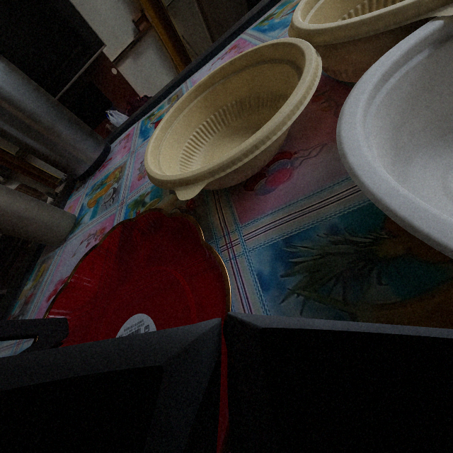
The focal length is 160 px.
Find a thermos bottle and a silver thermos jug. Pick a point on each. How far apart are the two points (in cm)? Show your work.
Thermos bottle: at (27, 217), depth: about 24.6 cm
Silver thermos jug: at (58, 148), depth: about 33.4 cm
Offset across the image: about 15.6 cm
Depth offset = 33.4 - 24.6 = 8.8 cm
Total distance = sqrt(offset across the image^2 + depth offset^2) = sqrt(15.6^2 + 8.8^2) = 17.9 cm
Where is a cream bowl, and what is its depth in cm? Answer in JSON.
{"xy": [258, 89], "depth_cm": 15.6}
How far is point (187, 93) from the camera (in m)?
0.170
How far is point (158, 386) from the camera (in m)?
0.032
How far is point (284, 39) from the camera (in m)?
0.119
